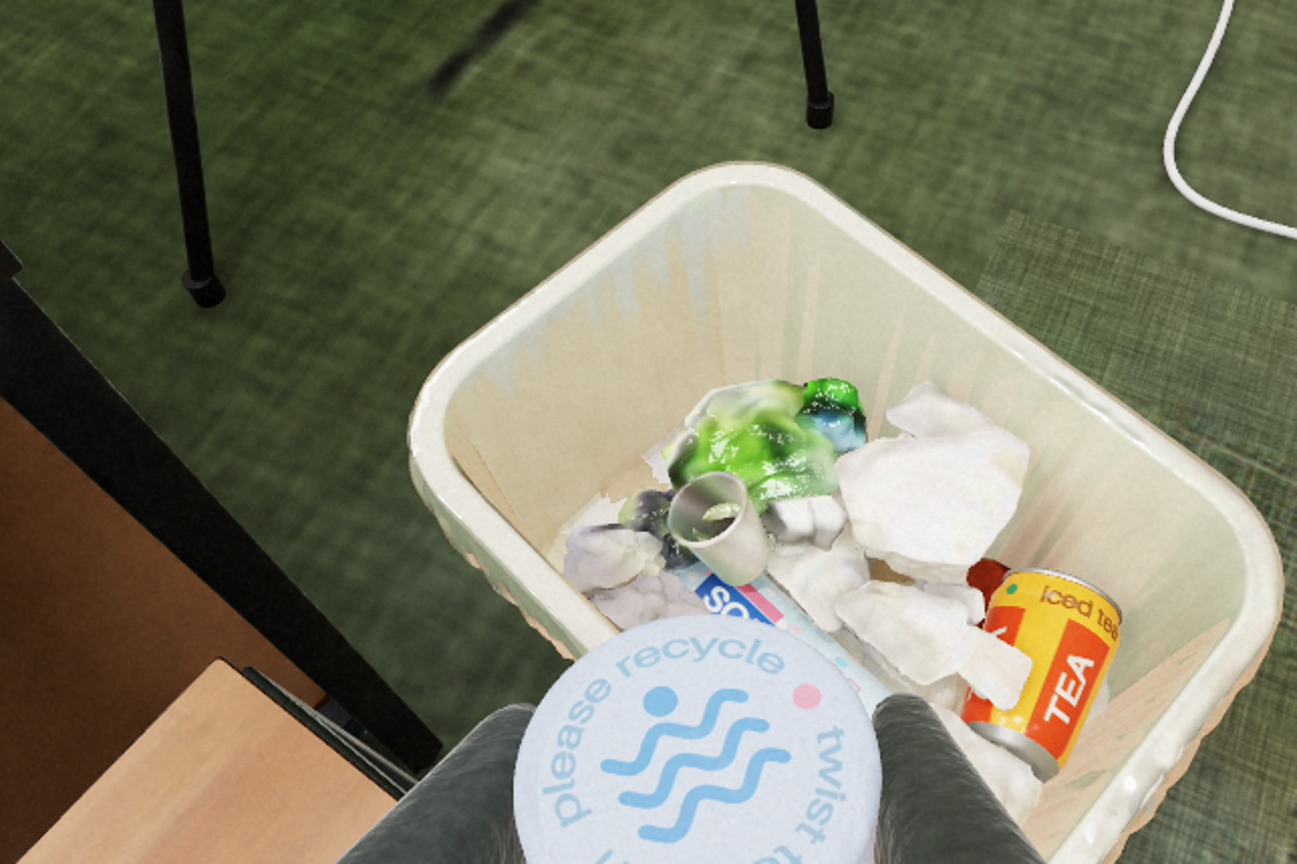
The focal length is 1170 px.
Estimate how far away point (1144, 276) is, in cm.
99.4
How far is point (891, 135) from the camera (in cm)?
108.0
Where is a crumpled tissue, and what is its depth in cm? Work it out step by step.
Pixel: (830, 591)
Opposite edges: (765, 510), (1019, 695)
Apparent size = √((1019 - 765)² + (695 - 510)²) = 314 px
Real size ≈ 14.5 cm
Depth = focal length × real size / apparent size = 1170 × 14.5 / 314 = 54.0 cm
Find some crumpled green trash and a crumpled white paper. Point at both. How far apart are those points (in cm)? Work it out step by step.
Crumpled green trash: pixel (730, 450), depth ≈ 57.4 cm
Crumpled white paper: pixel (897, 516), depth ≈ 52.0 cm
Offset across the image ≈ 8.0 cm
Depth offset = 57.4 - 52.0 = 5.4 cm
Total distance = √(offset across the image² + depth offset²) = √(8.0² + 5.4²) = 9.7 cm
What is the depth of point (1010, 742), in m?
0.524
